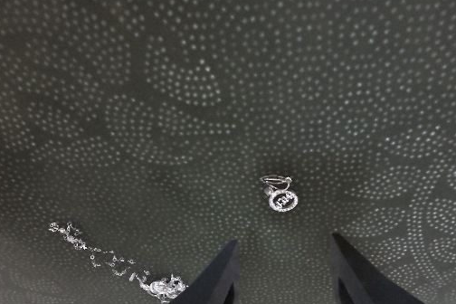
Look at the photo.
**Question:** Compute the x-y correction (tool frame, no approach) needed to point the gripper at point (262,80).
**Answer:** Left: 0.008 m, up: 0.063 m.

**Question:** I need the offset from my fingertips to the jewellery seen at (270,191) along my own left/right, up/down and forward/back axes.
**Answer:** Left: 0.006 m, up: 0.014 m, forward: 0.018 m.

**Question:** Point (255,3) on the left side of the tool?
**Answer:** Yes.

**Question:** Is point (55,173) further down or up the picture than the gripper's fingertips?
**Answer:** Up.

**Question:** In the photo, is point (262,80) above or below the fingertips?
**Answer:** Above.

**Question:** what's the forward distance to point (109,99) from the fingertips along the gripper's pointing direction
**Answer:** 0.015 m.

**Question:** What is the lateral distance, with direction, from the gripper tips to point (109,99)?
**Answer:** Left: 0.065 m.

